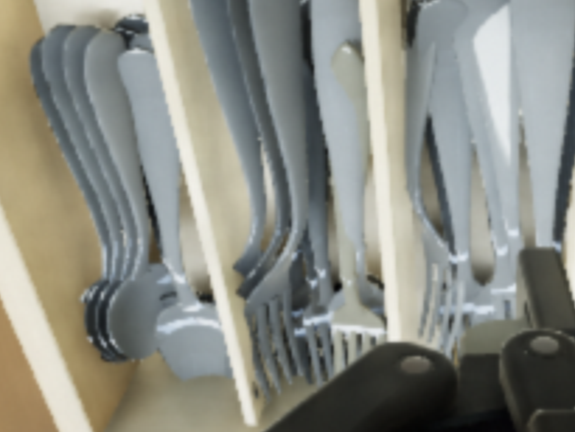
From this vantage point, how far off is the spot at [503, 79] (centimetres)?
Approximately 28 centimetres.
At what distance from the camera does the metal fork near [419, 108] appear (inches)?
Its depth is about 12 inches.
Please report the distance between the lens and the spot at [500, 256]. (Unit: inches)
It's 12 inches away.
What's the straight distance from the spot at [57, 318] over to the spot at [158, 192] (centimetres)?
Roughly 6 centimetres.
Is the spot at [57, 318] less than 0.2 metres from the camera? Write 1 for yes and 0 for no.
0
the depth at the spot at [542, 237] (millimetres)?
It's 303 millimetres away.
